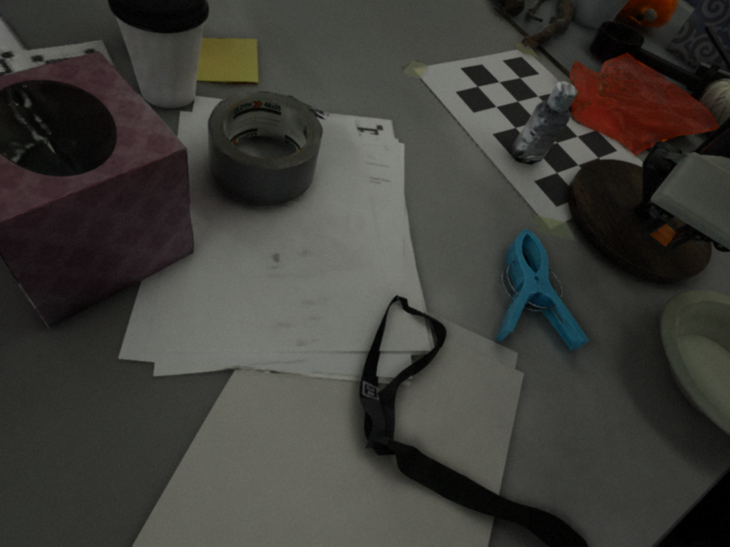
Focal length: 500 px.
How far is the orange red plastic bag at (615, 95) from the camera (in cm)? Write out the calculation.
True size ≈ 17.2 cm
Edge pixels: (571, 67), (678, 135)
Apparent size = √((678 − 571)² + (135 − 67)²) = 127 px
Distance from the camera = focal length × true size ÷ apparent size = 500 × 17.2 ÷ 127 = 67.7 cm
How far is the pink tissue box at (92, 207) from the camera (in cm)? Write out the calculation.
True size ≈ 16.3 cm
Edge pixels: (18, 71), (134, 284)
Apparent size = √((134 − 18)² + (284 − 71)²) = 243 px
Distance from the camera = focal length × true size ÷ apparent size = 500 × 16.3 ÷ 243 = 33.5 cm
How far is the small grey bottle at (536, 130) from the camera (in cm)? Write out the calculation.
True size ≈ 3.8 cm
Edge pixels: (525, 124), (554, 142)
Apparent size = √((554 − 525)² + (142 − 124)²) = 34 px
Distance from the camera = focal length × true size ÷ apparent size = 500 × 3.8 ÷ 34 = 55.9 cm
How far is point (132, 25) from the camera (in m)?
0.43
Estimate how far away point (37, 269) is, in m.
0.31
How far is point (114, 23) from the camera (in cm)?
57.3
